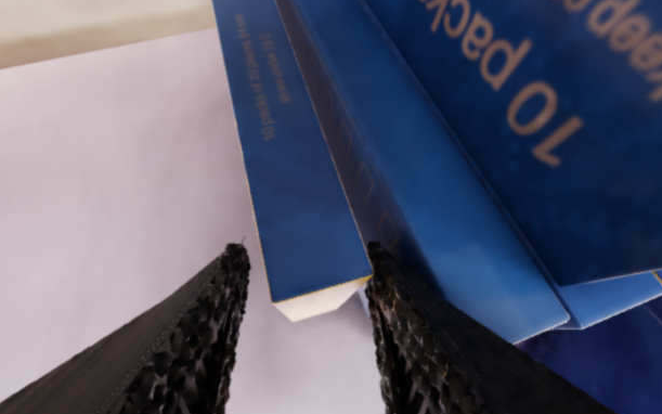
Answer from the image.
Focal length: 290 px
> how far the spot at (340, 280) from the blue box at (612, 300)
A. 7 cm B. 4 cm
A.
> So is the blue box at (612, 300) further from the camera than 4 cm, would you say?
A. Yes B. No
A.
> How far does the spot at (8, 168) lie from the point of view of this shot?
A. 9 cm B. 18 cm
B.
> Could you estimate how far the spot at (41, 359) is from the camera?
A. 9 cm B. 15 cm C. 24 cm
B.
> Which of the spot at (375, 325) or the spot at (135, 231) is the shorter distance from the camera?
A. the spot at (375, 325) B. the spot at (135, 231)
A.
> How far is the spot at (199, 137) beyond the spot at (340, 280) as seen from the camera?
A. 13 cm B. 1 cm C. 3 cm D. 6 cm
A.
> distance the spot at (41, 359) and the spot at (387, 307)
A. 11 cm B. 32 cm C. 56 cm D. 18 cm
D.
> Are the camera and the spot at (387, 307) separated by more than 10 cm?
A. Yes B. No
B.
